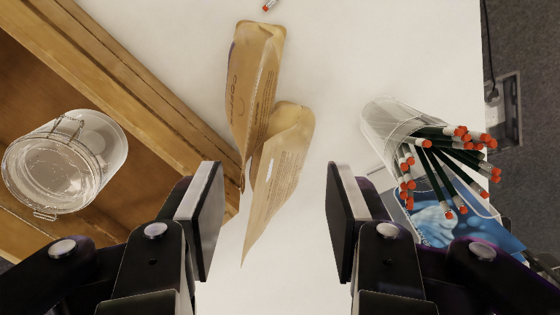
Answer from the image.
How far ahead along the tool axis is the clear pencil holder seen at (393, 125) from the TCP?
22.9 cm
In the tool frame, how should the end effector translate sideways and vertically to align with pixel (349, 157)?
10.5 cm to the right / 14.1 cm down
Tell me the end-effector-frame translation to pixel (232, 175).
5.5 cm to the left / 12.5 cm down / 24.6 cm forward
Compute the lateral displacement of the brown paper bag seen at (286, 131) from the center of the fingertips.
0.8 cm to the right
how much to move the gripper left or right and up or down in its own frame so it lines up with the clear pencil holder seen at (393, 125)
12.5 cm to the right / 5.5 cm down
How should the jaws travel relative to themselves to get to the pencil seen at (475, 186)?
19.1 cm to the right / 9.7 cm down / 16.8 cm forward
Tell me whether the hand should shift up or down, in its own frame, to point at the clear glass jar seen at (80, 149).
down
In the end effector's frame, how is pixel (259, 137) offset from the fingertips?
1.8 cm to the left / 5.0 cm down / 17.9 cm forward
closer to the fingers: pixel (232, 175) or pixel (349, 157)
pixel (232, 175)
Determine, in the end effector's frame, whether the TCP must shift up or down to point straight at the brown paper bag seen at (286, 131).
down
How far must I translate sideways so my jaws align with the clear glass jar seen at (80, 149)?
20.7 cm to the left
